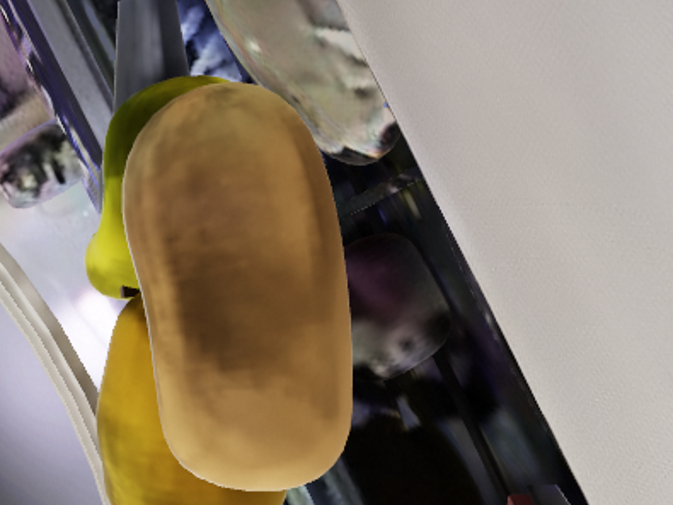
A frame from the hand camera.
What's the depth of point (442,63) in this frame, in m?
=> 1.061 m
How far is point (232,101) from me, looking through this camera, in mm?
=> 245 mm
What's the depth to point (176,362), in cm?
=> 23.8 cm
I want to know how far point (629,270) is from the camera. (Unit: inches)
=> 36.7 in
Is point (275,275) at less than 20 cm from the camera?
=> no
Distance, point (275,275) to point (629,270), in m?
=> 0.721 m
